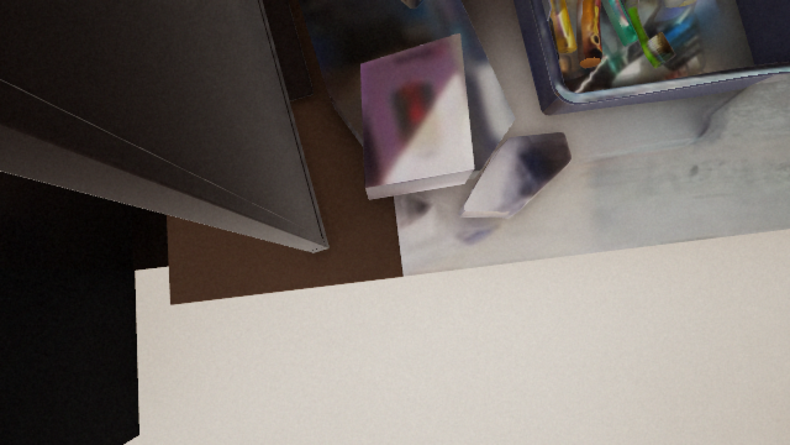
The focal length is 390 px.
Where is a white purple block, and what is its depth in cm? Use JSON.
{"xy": [542, 157], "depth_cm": 36.9}
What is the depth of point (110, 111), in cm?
9.5
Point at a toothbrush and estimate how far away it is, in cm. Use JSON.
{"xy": [656, 51], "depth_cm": 37.9}
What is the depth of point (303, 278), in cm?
37.9
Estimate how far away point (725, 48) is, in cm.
39.2
